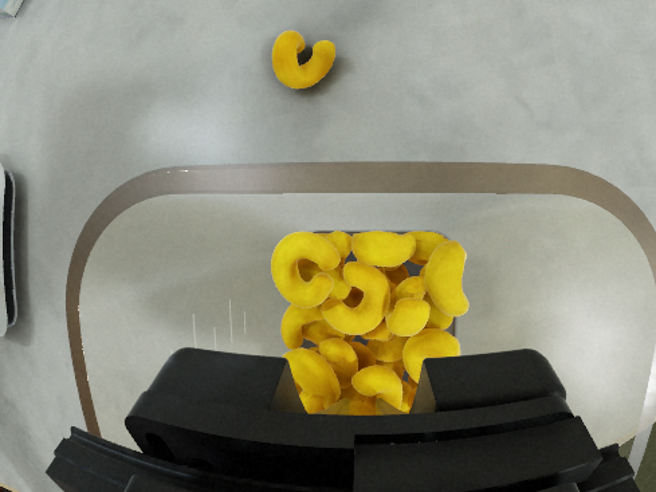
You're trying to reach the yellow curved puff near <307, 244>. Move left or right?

left

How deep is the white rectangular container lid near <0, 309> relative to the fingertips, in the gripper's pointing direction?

~0.028 metres

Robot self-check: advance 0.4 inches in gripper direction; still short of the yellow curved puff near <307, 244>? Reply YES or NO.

YES

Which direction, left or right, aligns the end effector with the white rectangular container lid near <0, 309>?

left

